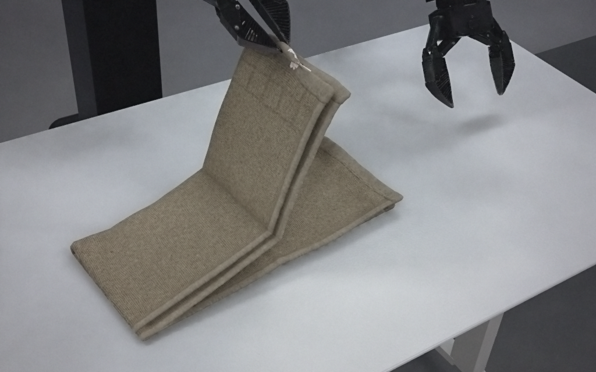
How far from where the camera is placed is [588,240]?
1.029 meters

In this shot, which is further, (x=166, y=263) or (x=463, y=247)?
(x=463, y=247)

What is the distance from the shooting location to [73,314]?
885mm

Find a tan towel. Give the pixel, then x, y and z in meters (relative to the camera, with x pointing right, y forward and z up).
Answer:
(271, 143), at (-0.031, 0.921, 0.051)

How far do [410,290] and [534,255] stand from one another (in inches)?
7.18

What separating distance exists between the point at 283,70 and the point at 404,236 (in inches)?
10.95

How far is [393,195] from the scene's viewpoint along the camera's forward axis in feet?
3.434

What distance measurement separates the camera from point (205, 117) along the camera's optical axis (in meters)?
1.198

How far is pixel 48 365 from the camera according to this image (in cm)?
82.9

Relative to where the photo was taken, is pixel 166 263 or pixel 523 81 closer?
pixel 166 263

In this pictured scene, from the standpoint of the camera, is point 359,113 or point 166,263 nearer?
point 166,263

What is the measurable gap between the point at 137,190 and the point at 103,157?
0.091m

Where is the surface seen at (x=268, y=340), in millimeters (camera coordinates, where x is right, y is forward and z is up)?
(-34, 872, -173)

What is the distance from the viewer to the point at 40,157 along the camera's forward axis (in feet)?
3.607

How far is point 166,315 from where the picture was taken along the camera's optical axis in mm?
875

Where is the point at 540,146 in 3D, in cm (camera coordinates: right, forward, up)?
(36.9, 118.9, 6.1)

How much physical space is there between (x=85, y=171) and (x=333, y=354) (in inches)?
17.74

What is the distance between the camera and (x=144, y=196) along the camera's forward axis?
1048 mm
